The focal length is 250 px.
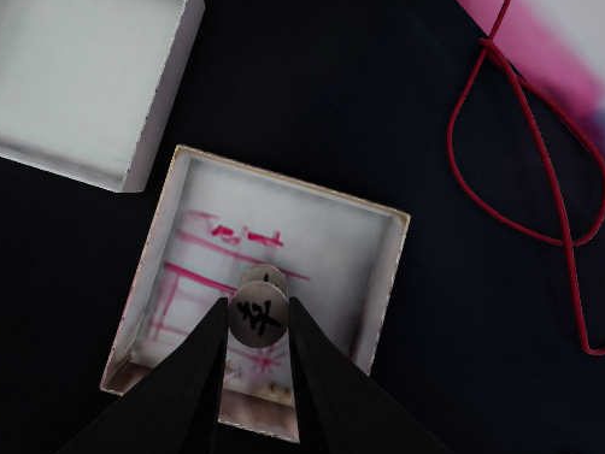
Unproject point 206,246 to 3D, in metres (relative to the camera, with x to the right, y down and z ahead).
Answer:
(-0.056, 0.011, 0.137)

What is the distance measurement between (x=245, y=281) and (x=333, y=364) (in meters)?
0.076

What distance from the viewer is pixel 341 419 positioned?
0.049 meters

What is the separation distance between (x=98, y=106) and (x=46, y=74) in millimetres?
35

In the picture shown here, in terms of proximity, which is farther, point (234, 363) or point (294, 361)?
point (234, 363)

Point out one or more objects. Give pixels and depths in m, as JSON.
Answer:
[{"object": "red charging cable", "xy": [503, 65], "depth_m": 0.154}, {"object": "white box lid", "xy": [119, 24], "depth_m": 0.132}]

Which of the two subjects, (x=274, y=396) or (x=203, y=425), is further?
(x=274, y=396)

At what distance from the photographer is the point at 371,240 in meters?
0.152

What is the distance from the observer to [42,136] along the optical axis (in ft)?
0.405

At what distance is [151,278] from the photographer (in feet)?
0.419

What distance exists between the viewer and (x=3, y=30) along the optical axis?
0.120 meters

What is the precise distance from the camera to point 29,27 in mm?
123

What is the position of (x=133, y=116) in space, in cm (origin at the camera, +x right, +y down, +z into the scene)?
(-10.0, -6.5, 13.3)

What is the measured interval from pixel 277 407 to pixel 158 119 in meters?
0.169

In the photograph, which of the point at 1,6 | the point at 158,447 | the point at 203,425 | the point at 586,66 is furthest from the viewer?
the point at 586,66

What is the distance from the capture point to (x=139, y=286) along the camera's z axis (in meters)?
0.115

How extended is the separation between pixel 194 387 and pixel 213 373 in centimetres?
3.2

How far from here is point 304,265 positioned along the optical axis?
0.146m
